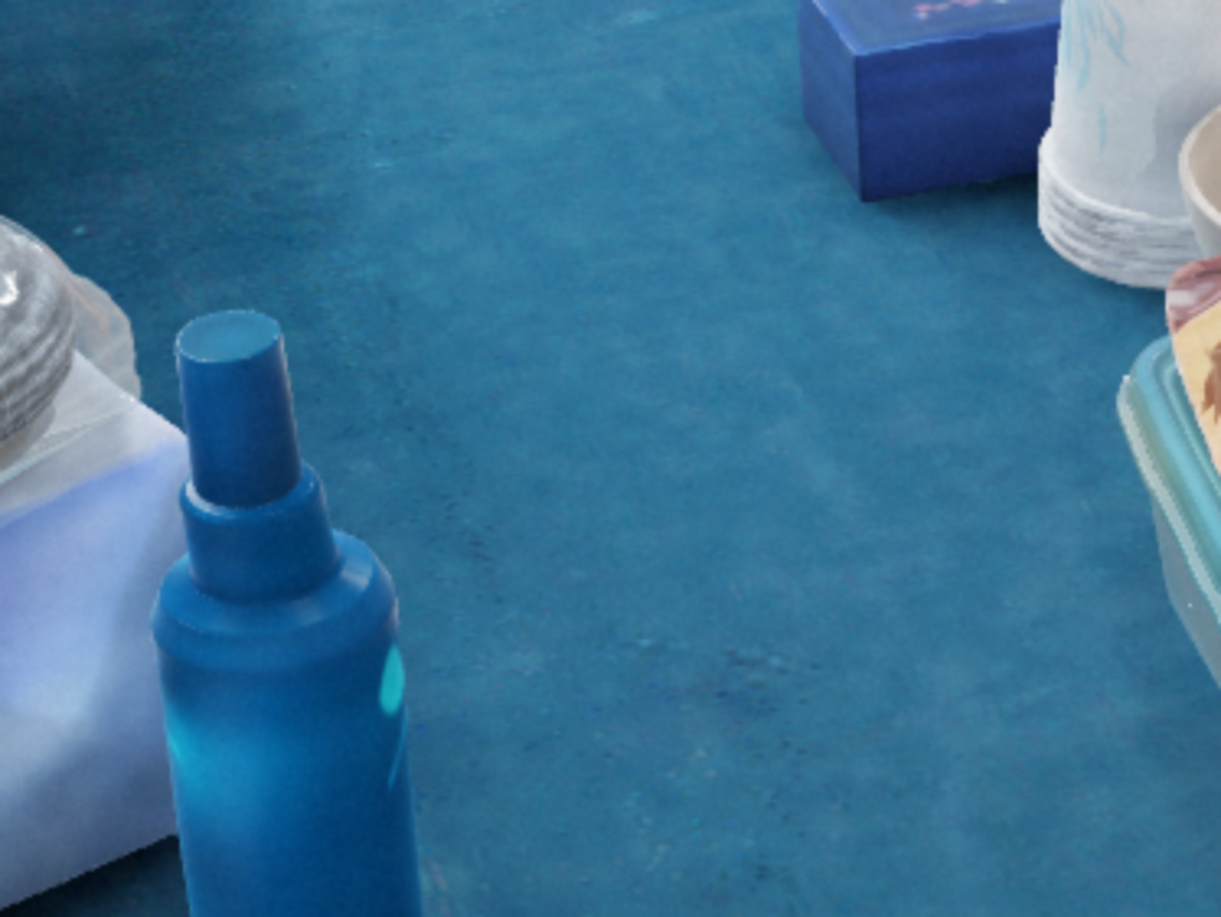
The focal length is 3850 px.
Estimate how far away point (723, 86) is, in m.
1.047
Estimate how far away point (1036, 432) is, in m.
0.890
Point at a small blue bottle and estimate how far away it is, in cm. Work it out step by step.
Position in the image: (315, 722)
Opposite edges: (163, 709), (404, 687)
Size in the image = sqrt((404 - 163)^2 + (709 - 687)^2) = 242 px
Physical size: about 4.1 cm
Depth = focal length * physical size / size in the image = 3850 * 4.1 / 242 = 65.2 cm
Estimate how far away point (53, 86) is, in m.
1.051
